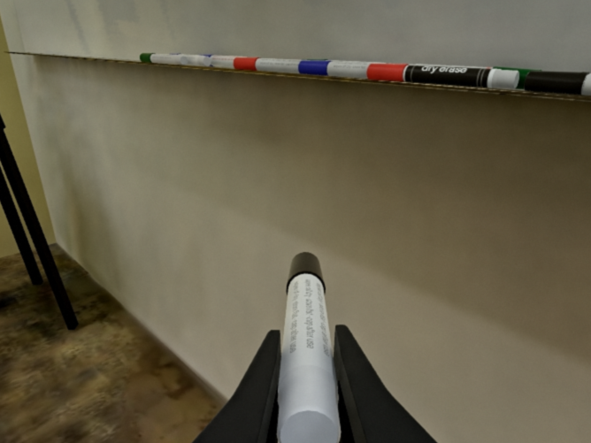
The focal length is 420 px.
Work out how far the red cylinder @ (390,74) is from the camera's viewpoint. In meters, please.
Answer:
0.401
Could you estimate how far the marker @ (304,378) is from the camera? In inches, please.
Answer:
4.0
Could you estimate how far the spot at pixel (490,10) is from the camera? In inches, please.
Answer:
15.0
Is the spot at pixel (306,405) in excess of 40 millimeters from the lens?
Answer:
Yes
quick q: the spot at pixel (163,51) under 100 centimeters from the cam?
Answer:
Yes
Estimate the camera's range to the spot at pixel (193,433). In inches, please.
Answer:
39.1
